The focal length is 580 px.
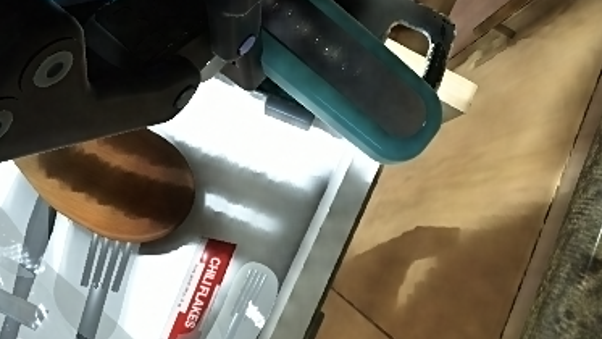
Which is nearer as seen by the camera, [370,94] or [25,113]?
[25,113]

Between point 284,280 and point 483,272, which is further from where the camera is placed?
point 483,272

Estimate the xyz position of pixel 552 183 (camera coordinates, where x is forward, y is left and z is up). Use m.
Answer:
(0.391, -0.177, -0.010)

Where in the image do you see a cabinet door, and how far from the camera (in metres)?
(473, 215), 0.507 metres

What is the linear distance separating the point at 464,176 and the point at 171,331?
0.332 m

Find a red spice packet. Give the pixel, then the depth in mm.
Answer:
(196, 284), 369 mm

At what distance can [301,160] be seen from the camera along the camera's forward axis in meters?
0.385

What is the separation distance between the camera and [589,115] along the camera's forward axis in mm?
381

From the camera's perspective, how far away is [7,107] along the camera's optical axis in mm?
73

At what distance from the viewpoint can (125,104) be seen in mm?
99

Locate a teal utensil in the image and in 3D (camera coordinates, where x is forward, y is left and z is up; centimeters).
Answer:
(357, 94), at (14.9, -1.5, 1.9)

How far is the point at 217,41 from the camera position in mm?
119

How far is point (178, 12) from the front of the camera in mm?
119

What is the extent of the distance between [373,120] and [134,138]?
0.785ft

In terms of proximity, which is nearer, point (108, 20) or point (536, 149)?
point (108, 20)

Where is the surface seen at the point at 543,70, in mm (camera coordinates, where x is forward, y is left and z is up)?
(498, -219, 90)

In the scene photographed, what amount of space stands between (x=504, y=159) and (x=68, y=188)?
34.2 cm

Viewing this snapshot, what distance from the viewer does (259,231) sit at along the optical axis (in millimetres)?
379

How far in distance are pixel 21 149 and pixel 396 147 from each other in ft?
0.298

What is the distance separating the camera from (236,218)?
37.8 centimetres
